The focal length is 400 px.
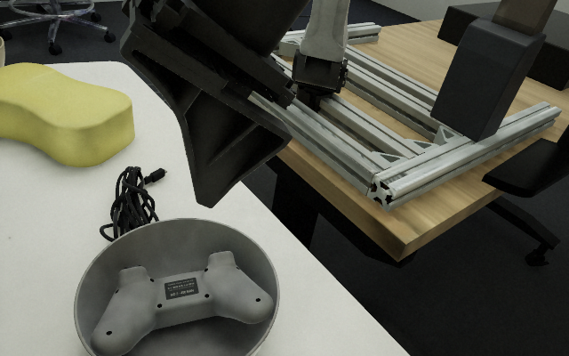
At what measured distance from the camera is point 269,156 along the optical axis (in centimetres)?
24.0

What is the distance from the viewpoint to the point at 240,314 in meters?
0.342

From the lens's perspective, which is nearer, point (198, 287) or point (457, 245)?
point (198, 287)

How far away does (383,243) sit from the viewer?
502 mm

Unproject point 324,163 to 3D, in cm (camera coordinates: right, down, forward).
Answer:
(5.8, -2.1, 58.1)

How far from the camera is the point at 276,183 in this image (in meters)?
0.832

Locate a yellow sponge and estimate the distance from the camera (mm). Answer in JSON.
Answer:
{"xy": [47, 112], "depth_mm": 532}

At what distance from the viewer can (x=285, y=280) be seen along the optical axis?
453 millimetres

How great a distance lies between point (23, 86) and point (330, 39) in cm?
44.1

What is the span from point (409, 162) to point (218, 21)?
39.6 centimetres

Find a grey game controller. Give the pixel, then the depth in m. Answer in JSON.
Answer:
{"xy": [207, 293], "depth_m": 0.372}

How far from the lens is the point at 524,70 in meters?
0.565

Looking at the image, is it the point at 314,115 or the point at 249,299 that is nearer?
the point at 249,299

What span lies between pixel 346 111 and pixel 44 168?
440 millimetres

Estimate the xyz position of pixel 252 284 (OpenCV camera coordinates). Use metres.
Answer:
(-0.029, 0.098, 0.370)

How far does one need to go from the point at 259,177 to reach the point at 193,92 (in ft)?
5.100

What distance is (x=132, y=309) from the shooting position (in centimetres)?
33.6

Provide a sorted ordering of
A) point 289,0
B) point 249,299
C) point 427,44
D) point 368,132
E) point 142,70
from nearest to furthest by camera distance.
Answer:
point 142,70 < point 289,0 < point 249,299 < point 368,132 < point 427,44

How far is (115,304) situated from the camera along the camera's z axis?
341mm
